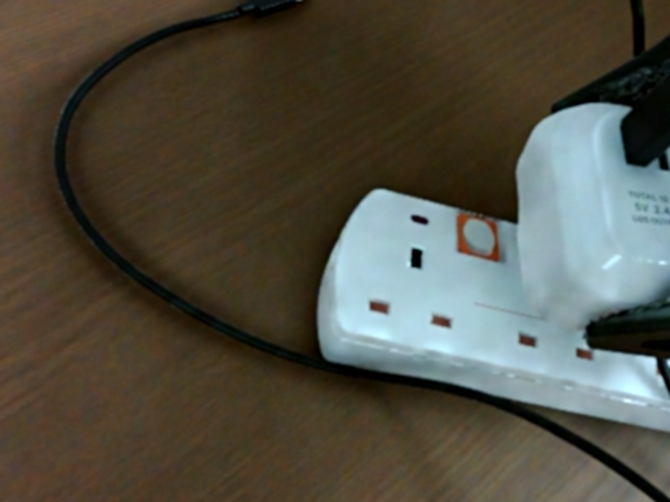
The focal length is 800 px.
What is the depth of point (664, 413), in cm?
29.5
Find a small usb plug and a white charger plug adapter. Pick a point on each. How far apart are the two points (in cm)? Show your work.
Small usb plug: pixel (272, 0), depth ≈ 34.3 cm
White charger plug adapter: pixel (644, 232), depth ≈ 21.5 cm
Offset across the image ≈ 16.5 cm
Depth offset = 34.3 - 21.5 = 12.8 cm
Straight-line distance = √(offset across the image² + depth offset²) = √(16.5² + 12.8²) = 20.9 cm
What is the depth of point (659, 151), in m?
0.214
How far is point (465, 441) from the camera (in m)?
0.285
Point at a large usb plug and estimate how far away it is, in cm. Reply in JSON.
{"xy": [647, 134], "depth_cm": 21.2}
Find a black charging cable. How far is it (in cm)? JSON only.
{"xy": [61, 170], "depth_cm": 26.8}
